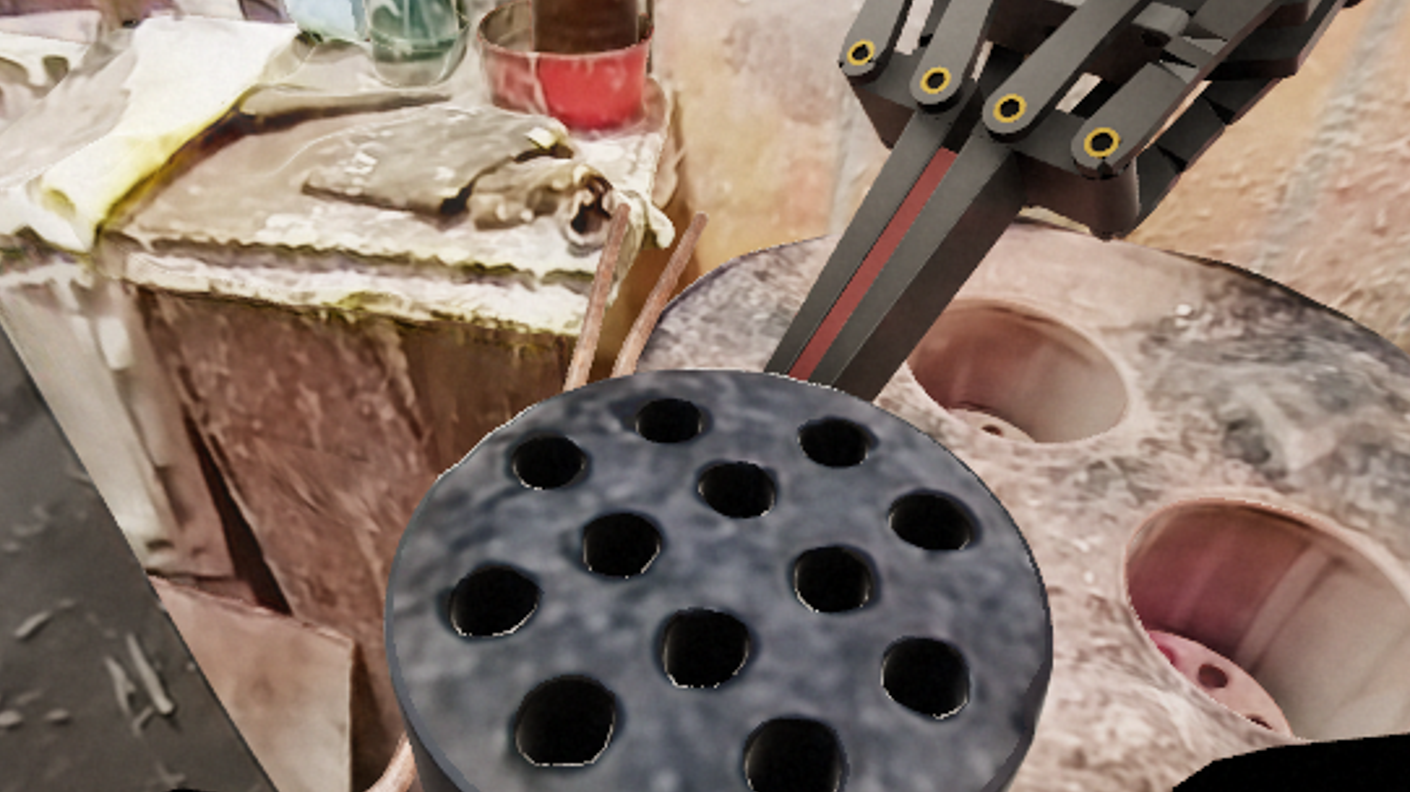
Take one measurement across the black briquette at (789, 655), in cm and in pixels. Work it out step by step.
Real size ≈ 9.3 cm
Endpoints: (386, 655), (1052, 655)
Size in the image = 1052 - 386 = 666 px
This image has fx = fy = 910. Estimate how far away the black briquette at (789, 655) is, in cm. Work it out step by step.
Distance = focal length × real size / size in the image = 910 × 9.3 / 666 = 12.7 cm
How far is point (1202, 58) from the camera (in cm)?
16.5
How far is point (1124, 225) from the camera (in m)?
0.19
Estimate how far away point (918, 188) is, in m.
0.19
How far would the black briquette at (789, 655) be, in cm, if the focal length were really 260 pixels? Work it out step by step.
Distance = focal length × real size / size in the image = 260 × 9.3 / 666 = 3.6 cm
